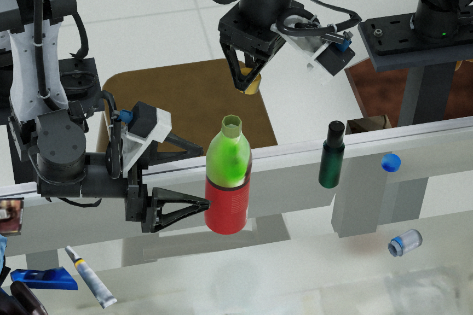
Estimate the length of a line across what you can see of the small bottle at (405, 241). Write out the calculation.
Real size: about 4.5 cm
Opposite edges: (389, 251), (420, 234)
Apparent size = sqrt((420 - 389)^2 + (251 - 234)^2) = 35 px
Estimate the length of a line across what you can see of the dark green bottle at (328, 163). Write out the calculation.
Real size: about 2.9 cm
Opposite edges: (320, 162), (342, 166)
Apparent size = sqrt((342 - 320)^2 + (166 - 162)^2) = 22 px
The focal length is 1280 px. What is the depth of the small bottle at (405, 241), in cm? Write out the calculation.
Depth = focal length * real size / apparent size = 1280 * 4.5 / 35 = 164.6 cm
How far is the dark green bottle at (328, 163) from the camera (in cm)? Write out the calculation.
Depth = focal length * real size / apparent size = 1280 * 2.9 / 22 = 168.7 cm
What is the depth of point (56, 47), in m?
1.474
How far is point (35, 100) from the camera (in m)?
1.529
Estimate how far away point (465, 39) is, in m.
1.881
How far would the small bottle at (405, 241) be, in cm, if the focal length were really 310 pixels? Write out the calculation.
Depth = focal length * real size / apparent size = 310 * 4.5 / 35 = 39.9 cm
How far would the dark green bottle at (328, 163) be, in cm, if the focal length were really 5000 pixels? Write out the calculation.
Depth = focal length * real size / apparent size = 5000 * 2.9 / 22 = 659.1 cm
